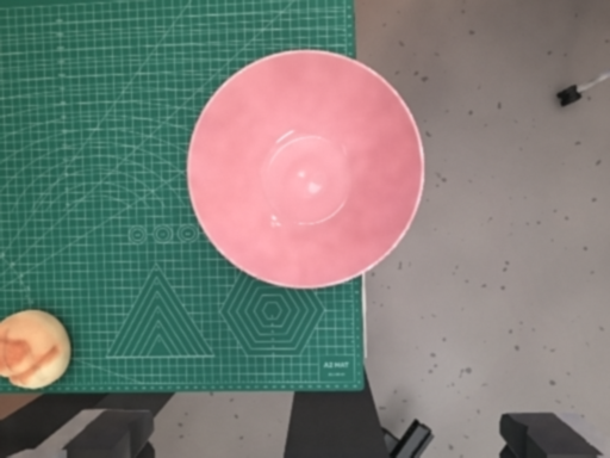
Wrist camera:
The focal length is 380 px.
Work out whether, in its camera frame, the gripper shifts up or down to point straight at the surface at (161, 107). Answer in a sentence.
Nudge it up.
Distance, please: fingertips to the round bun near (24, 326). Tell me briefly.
Approximately 43.7cm.
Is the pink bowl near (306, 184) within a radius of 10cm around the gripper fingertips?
no
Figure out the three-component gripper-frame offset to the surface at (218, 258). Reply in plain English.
To get to the surface at (218, 258): 11.5cm left, 0.4cm up and 33.2cm forward.
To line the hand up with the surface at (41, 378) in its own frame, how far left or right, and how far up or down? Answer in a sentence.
The alignment correction needed for the surface at (41, 378) in gripper coordinates is 29.9cm left and 12.3cm down.
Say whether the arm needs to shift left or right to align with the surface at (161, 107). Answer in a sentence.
It's left for the surface at (161, 107).
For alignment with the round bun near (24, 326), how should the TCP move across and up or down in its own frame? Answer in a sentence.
The in-plane displacement from the gripper axis to the round bun near (24, 326) amounts to 31.3cm left and 6.5cm down.
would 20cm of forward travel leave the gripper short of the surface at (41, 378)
yes
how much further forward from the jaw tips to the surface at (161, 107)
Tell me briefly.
33.4cm or so.
